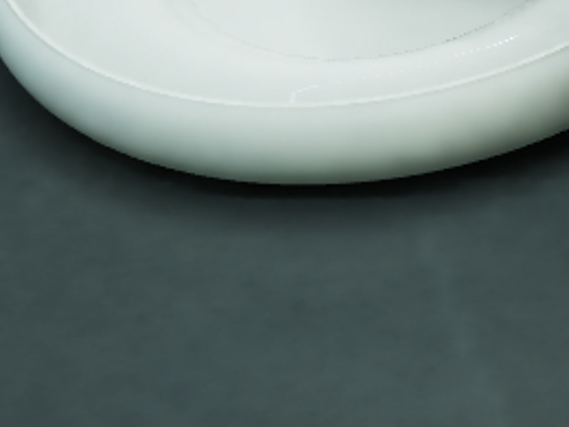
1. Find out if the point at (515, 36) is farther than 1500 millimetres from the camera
Nope.
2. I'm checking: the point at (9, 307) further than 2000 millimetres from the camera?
Nope.
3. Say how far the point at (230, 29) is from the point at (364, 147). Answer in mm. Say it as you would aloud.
Forty-one millimetres.
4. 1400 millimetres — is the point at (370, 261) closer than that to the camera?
Yep.
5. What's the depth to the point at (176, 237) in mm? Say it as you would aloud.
Eight hundred twenty-one millimetres.
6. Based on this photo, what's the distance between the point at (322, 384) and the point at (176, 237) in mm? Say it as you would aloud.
Thirty-six millimetres.
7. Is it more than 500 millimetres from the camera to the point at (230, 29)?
Yep.
